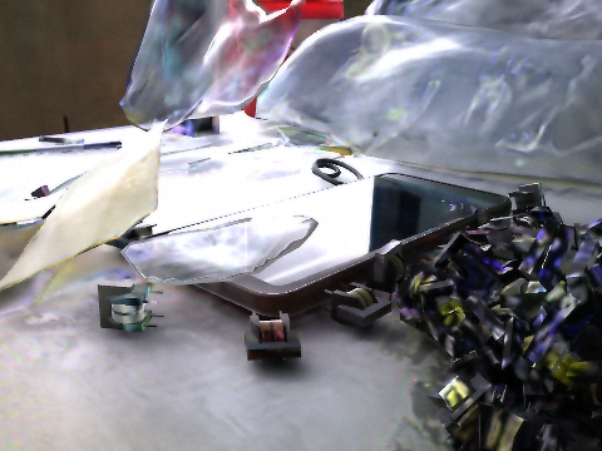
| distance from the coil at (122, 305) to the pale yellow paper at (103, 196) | 50 millimeters. |
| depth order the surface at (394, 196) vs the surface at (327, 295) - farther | The surface at (394, 196). |
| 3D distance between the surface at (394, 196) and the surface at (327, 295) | 107 millimeters. |
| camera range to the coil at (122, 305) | 194 millimeters. |
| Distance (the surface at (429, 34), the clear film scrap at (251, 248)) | 319 millimeters. |
